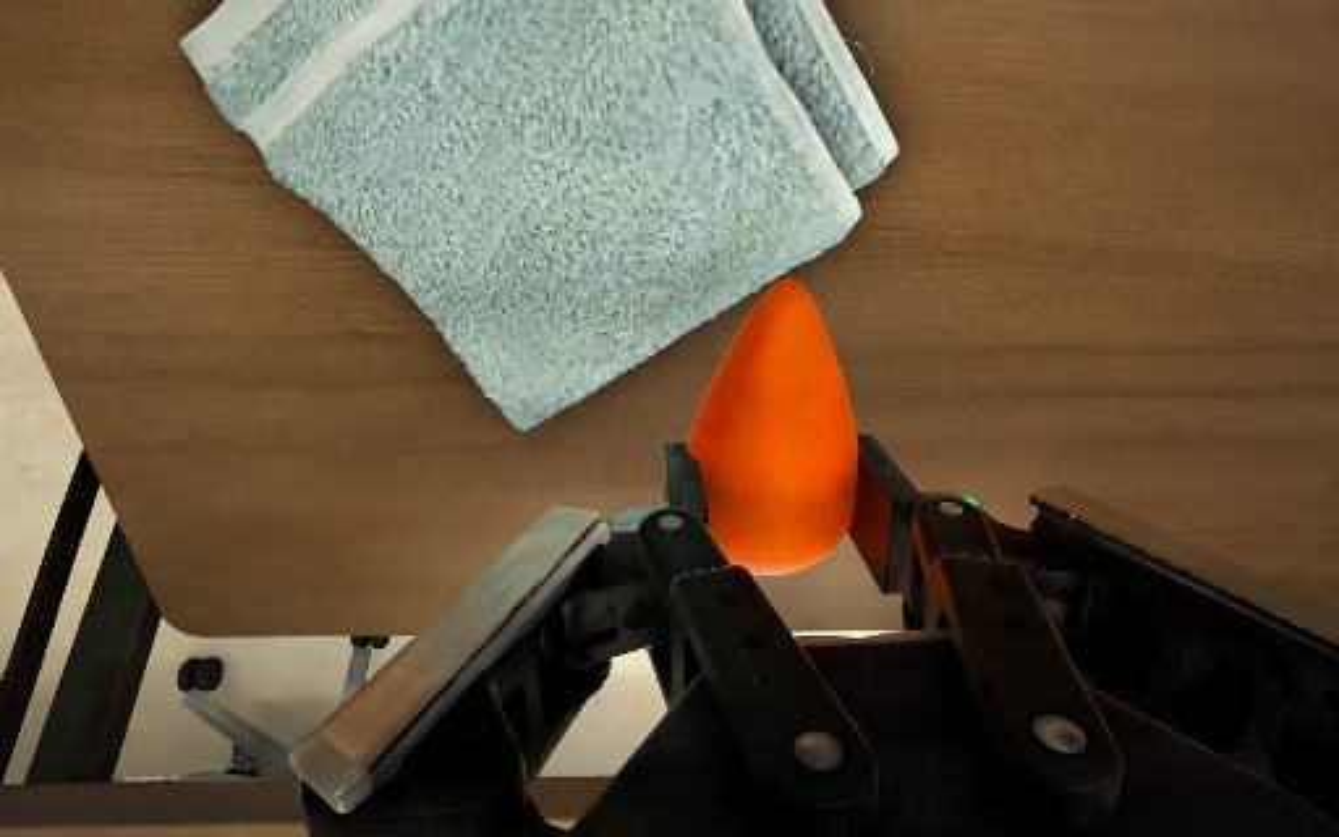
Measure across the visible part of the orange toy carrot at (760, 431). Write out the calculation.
Actual span ≈ 3.7 cm
Edge pixels: (687, 451), (852, 408)
Span in pixels = sqrt((852 - 687)^2 + (451 - 408)^2) = 171 px
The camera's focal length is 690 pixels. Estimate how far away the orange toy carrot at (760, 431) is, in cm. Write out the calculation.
Depth = focal length * actual span / span in pixels = 690 * 3.7 / 171 = 14.9 cm
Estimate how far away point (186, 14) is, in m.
0.23
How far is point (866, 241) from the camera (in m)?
0.27
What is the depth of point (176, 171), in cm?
25.0
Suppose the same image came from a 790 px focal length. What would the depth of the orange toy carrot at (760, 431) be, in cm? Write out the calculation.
Depth = focal length * actual span / span in pixels = 790 * 3.7 / 171 = 17.1 cm
